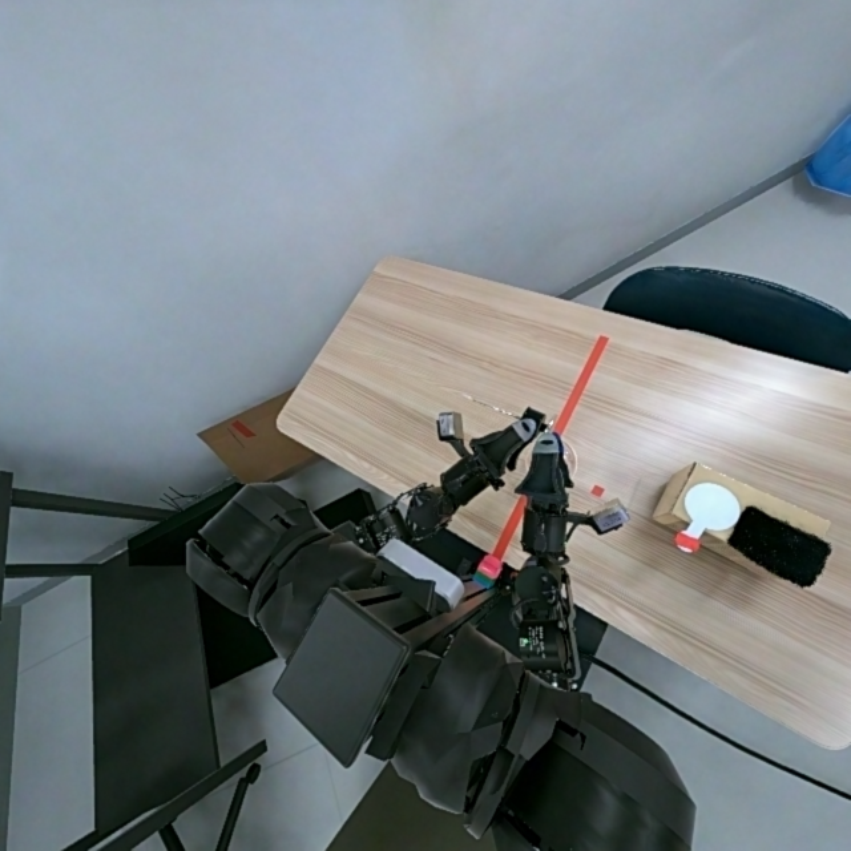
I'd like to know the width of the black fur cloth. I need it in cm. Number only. 7.5
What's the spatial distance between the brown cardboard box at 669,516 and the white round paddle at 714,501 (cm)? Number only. 6.6
